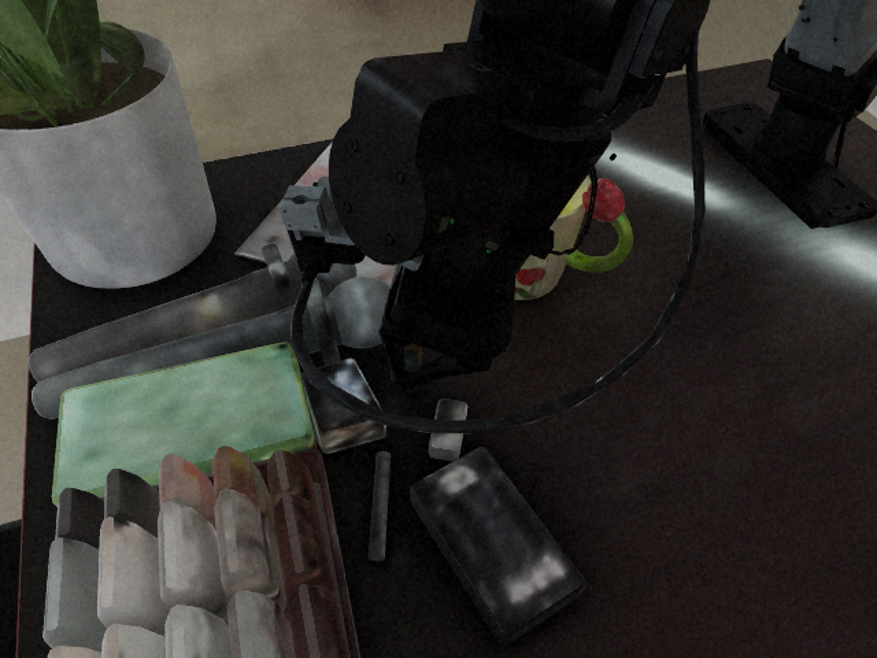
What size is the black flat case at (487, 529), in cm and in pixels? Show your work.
Actual size: about 10.5 cm
Edge pixels: (445, 466), (546, 618)
Size in the image = sqrt((546 - 445)^2 + (618 - 466)^2) = 182 px
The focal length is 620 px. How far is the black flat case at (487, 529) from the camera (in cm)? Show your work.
Distance = focal length * actual size / size in the image = 620 * 10.5 / 182 = 35.8 cm
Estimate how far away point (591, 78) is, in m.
0.253
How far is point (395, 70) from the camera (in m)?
0.216
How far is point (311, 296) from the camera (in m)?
0.436
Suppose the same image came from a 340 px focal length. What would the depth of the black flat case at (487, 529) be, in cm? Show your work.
Distance = focal length * actual size / size in the image = 340 * 10.5 / 182 = 19.6 cm
